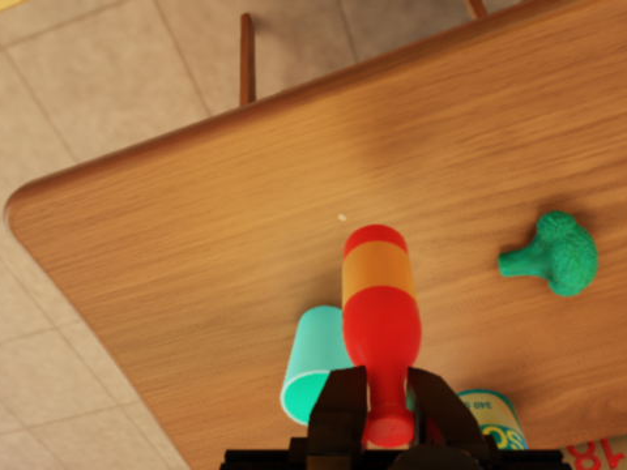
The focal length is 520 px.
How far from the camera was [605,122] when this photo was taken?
0.27 m

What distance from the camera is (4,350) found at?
137.5 cm

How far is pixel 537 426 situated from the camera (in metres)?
0.40

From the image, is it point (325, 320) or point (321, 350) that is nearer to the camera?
point (321, 350)

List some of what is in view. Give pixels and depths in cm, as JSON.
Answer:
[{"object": "green broccoli", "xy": [572, 257], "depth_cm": 28.4}, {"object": "red ketchup bottle", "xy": [392, 304], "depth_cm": 19.8}]

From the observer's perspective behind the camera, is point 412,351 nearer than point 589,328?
Yes

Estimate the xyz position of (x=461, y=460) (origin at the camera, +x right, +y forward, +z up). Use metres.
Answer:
(0.038, 0.129, -0.057)

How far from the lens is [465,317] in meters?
0.35

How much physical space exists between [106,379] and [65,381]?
111 millimetres

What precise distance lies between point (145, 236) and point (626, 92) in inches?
11.24

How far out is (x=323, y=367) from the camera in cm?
29.2

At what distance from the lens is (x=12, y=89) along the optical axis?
1.01m

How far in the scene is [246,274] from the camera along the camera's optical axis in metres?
0.34

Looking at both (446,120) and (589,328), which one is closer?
(446,120)

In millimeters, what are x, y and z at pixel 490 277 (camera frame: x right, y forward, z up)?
(115, 329, -27)

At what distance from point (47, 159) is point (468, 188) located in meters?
1.01

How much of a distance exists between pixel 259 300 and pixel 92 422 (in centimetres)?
138.6

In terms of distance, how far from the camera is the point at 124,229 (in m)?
0.33
